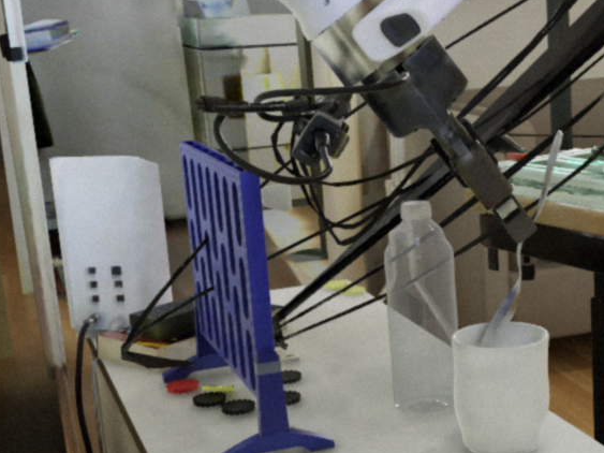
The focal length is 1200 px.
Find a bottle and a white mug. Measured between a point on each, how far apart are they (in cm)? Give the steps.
Bottle: at (411, 264), depth ≈ 106.9 cm
White mug: at (512, 390), depth ≈ 98.0 cm
Offset across the image ≈ 13.8 cm
Depth offset = 106.9 − 98.0 = 8.9 cm
Distance = √(offset across the image² + depth offset²) = √(13.8² + 8.9²) = 16.4 cm
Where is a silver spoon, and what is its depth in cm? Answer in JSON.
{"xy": [507, 303], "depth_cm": 102.4}
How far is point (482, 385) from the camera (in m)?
0.98
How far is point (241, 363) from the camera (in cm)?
107.4
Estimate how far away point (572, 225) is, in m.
1.54
